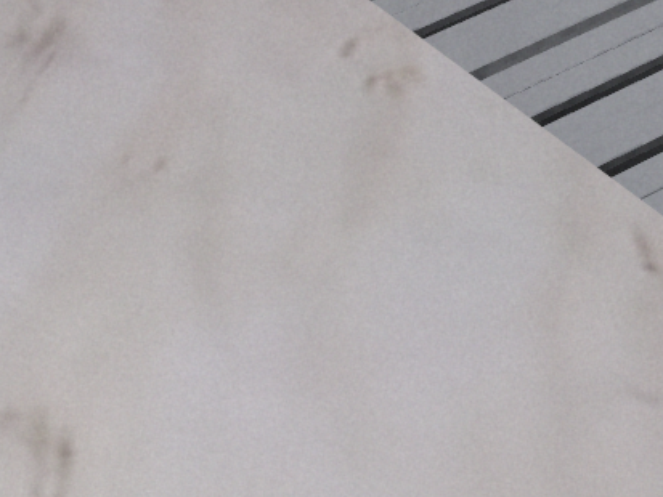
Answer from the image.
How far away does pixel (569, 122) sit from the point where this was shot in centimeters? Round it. 63
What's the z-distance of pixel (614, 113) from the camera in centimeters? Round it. 63
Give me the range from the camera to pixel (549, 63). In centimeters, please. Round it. 67
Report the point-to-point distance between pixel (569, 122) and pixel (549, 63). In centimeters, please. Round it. 4
